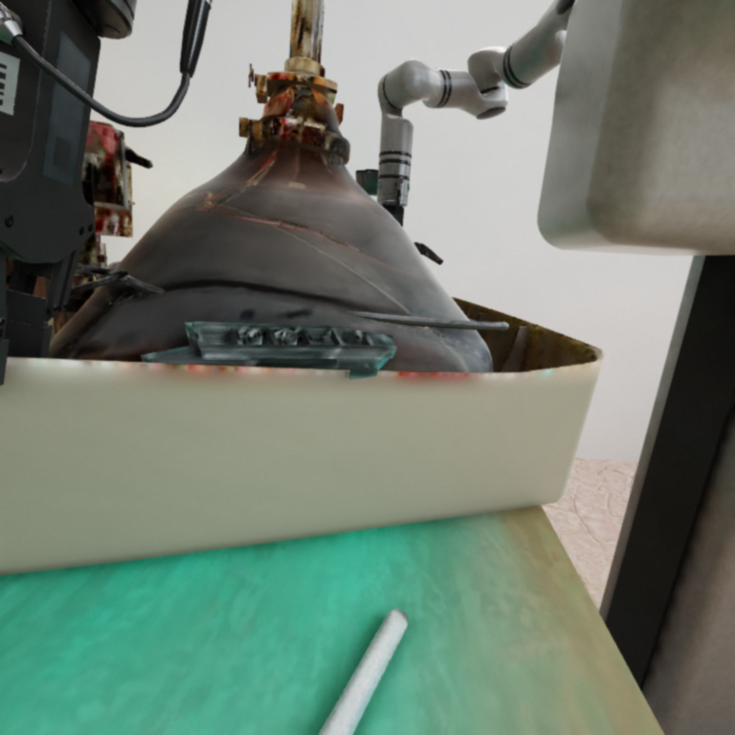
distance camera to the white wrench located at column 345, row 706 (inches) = 5.8
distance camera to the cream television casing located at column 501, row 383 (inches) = 9.7
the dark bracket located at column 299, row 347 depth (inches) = 8.5
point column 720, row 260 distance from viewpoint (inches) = 16.5
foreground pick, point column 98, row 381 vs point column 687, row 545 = point column 98, row 381
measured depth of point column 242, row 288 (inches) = 9.7
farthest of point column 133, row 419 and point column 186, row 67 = point column 133, row 419
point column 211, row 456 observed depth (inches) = 8.2
